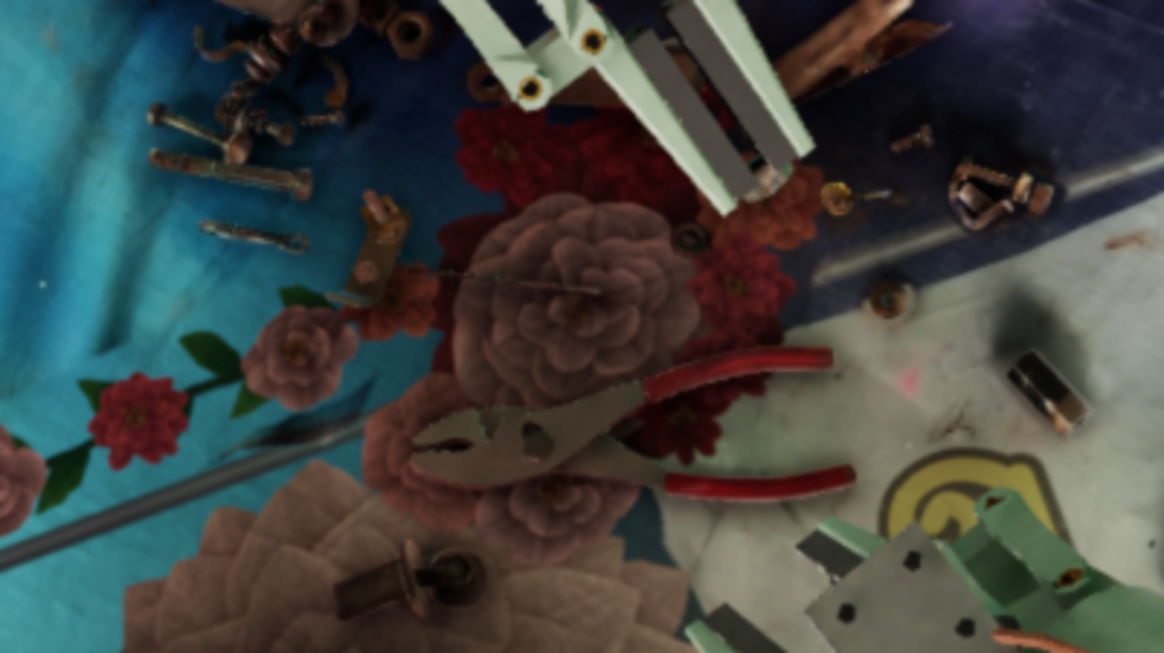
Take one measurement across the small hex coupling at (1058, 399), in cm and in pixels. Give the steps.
True size: about 3.3 cm
Endpoints: (1018, 359), (1082, 423)
Size in pixels = sqrt((1082 - 1018)^2 + (423 - 359)^2) = 91 px
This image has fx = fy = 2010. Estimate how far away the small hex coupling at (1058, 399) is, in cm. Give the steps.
Distance = focal length * true size / size in pixels = 2010 * 3.3 / 91 = 72.9 cm
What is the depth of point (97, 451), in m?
0.783
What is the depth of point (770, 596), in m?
0.744
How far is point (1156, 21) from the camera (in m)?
0.787
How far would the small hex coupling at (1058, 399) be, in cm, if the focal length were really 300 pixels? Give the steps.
Distance = focal length * true size / size in pixels = 300 * 3.3 / 91 = 10.9 cm
